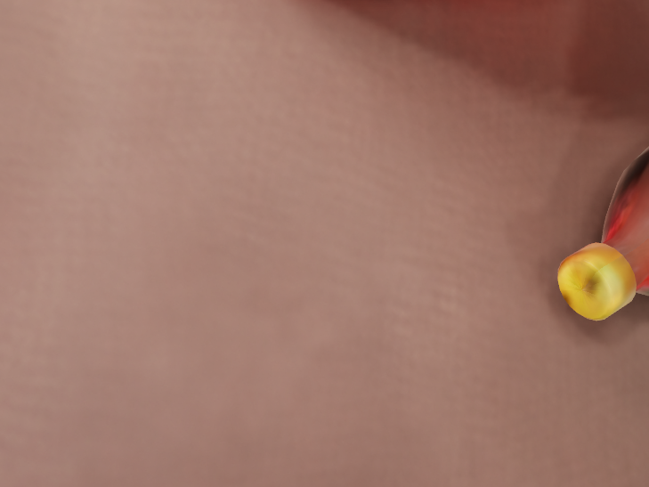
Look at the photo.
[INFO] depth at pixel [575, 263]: 396 millimetres
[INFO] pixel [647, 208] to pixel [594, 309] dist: 53 millimetres
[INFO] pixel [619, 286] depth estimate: 389 millimetres
